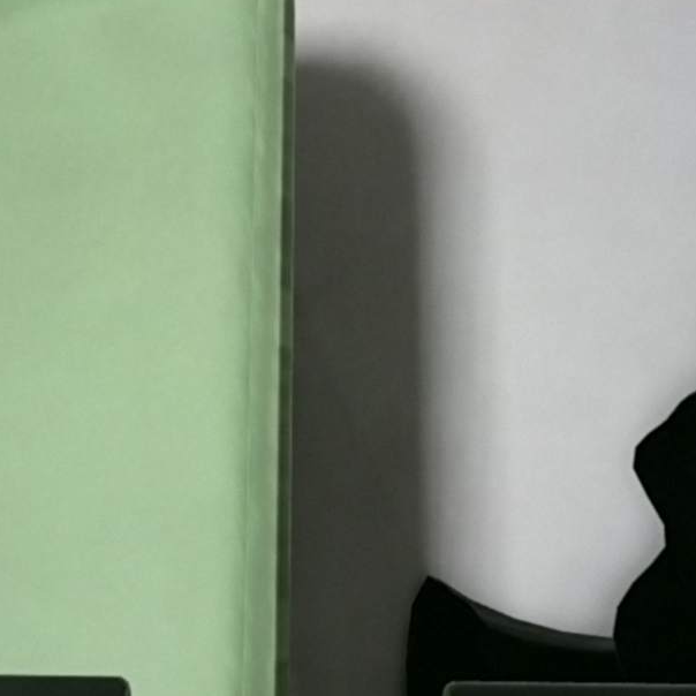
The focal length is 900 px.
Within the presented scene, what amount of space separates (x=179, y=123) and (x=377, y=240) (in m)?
0.07

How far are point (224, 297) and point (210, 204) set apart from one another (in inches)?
0.80

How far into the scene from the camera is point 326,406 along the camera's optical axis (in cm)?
23.4

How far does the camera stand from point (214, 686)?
0.530ft

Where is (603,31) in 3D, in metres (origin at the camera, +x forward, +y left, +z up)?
(0.246, -0.069, 0.086)

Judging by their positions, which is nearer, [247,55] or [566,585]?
[247,55]

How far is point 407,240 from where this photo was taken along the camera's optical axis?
0.24 meters

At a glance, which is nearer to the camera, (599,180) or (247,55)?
(247,55)

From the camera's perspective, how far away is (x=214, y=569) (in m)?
0.17

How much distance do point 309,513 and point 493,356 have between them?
0.200ft

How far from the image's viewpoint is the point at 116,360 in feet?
0.59

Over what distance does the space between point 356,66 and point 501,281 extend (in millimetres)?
74

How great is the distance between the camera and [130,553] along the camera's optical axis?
0.564ft

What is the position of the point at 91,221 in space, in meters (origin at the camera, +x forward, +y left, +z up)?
(0.190, 0.056, 0.027)

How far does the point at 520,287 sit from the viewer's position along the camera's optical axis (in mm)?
235

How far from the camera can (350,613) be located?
0.735ft

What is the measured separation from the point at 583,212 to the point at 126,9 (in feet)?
0.41

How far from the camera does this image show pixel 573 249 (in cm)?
23.6

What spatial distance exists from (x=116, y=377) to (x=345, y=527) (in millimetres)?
76

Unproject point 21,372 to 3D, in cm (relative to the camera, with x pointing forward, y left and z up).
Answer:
(18.9, 7.0, -0.5)
